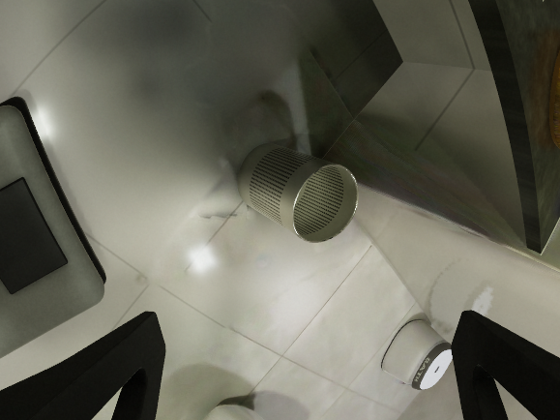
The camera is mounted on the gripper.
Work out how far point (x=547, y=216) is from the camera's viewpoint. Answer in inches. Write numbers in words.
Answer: Twenty-three inches
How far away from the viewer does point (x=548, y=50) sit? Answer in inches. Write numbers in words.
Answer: Sixteen inches
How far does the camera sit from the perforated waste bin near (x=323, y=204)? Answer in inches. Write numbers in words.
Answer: Forty-one inches
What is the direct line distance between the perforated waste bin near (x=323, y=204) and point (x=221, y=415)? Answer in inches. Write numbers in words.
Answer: Thirty-five inches
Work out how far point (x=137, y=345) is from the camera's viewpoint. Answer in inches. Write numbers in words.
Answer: Three inches
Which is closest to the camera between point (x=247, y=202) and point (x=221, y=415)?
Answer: Point (x=247, y=202)
